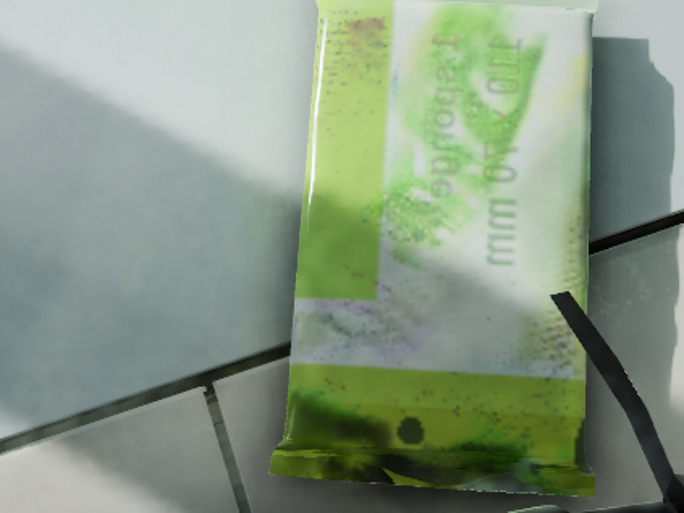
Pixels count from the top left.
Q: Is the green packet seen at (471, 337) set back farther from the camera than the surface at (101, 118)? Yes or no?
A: No
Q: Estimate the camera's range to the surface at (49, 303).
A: About 276 millimeters
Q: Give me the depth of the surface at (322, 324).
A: About 253 millimeters
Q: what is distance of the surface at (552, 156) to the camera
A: About 261 millimeters
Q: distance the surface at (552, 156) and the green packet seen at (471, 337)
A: About 50 millimeters
